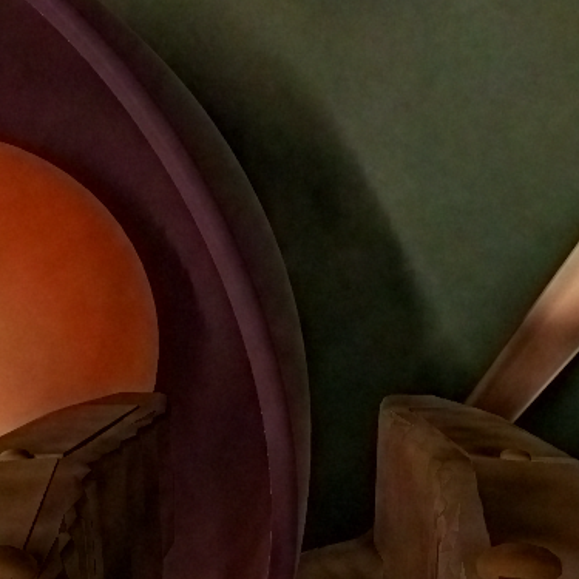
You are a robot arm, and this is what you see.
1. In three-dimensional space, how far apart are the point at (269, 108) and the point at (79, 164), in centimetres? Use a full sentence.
The distance separating the point at (269, 108) and the point at (79, 164) is roughly 3.7 centimetres.
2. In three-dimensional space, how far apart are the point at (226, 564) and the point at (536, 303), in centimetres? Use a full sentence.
The distance separating the point at (226, 564) and the point at (536, 303) is roughly 6.9 centimetres.
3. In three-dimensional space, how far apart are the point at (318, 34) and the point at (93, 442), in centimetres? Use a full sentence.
The distance separating the point at (318, 34) and the point at (93, 442) is roughly 8.8 centimetres.
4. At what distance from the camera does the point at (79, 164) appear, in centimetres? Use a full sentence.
In camera coordinates, the point at (79, 164) has a depth of 20.0 centimetres.
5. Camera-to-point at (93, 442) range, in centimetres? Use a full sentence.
Relative to the camera, the point at (93, 442) sits at a depth of 12.5 centimetres.
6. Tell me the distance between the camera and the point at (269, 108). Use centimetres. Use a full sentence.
The point at (269, 108) is at a depth of 19.1 centimetres.
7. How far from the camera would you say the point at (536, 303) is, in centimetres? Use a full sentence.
The distance from the camera to the point at (536, 303) comes out to 17.3 centimetres.
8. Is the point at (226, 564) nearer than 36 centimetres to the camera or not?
Yep
